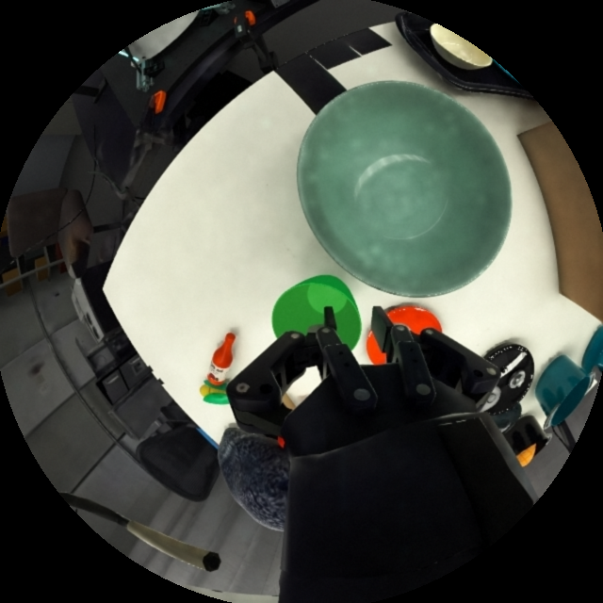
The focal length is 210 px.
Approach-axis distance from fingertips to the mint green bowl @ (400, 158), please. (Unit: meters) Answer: 0.053
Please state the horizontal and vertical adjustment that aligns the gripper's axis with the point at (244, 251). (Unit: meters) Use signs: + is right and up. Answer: -0.118, 0.038
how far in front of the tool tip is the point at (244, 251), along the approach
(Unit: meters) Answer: 0.101
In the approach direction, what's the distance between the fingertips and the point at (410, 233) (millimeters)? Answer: 49
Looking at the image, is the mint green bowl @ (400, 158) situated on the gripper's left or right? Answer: right
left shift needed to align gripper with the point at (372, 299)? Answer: No
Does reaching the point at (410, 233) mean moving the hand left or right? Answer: right
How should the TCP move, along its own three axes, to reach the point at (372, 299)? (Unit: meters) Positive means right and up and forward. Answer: 0.037, -0.012, 0.071
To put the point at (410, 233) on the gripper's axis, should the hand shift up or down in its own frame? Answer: up
